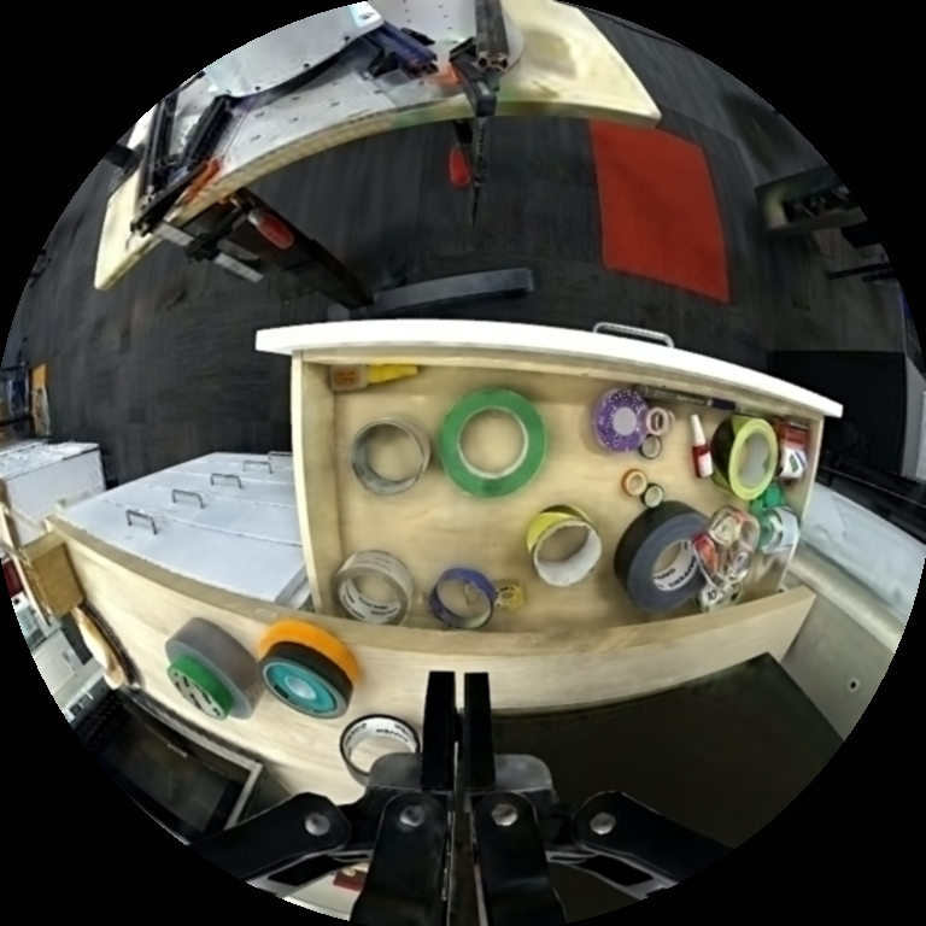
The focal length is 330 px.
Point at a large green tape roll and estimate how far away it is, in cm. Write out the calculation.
Position in the image: (537, 451)
Edge pixels: (454, 481), (531, 403)
Span in the image = √((531 - 454)² + (481 - 403)²) = 110 px
Physical span ≈ 11.8 cm
Depth = focal length · physical span / span in the image = 330 · 11.8 / 110 = 35.4 cm
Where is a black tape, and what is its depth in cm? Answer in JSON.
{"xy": [685, 578], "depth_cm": 36.3}
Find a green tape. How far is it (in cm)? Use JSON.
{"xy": [188, 675], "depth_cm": 20.8}
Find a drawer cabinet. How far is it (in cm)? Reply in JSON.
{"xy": [265, 560], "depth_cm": 38.5}
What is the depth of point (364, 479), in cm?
34.9
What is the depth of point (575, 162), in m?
0.84
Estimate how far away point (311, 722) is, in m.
0.31
